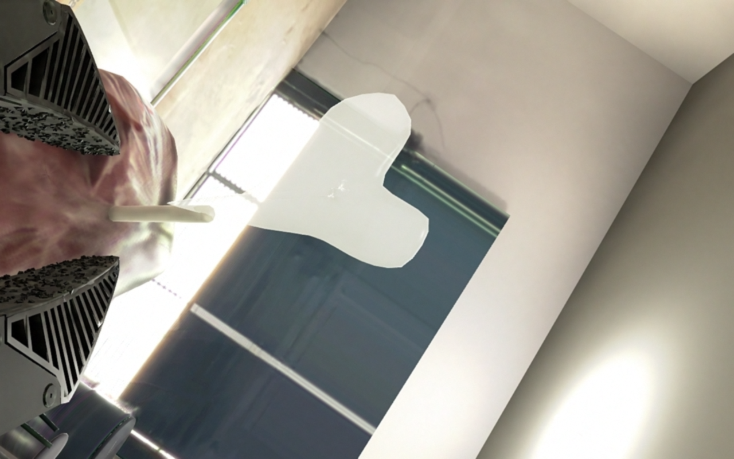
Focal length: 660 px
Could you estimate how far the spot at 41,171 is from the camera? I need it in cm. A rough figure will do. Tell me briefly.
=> The spot at 41,171 is at a depth of 22 cm.
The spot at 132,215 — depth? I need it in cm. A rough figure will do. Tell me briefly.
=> The spot at 132,215 is at a depth of 24 cm.
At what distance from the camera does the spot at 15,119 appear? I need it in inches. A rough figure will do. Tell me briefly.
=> The camera sees the spot at 15,119 at a depth of 6 in.
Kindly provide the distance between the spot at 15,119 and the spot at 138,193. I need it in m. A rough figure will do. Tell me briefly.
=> Going straight from the spot at 15,119 to the spot at 138,193 covers 0.11 m.
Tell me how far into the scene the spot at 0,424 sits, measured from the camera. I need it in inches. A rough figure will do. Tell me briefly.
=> The camera is separated from the spot at 0,424 by 5 in.
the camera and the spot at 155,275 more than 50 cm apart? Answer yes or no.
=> no
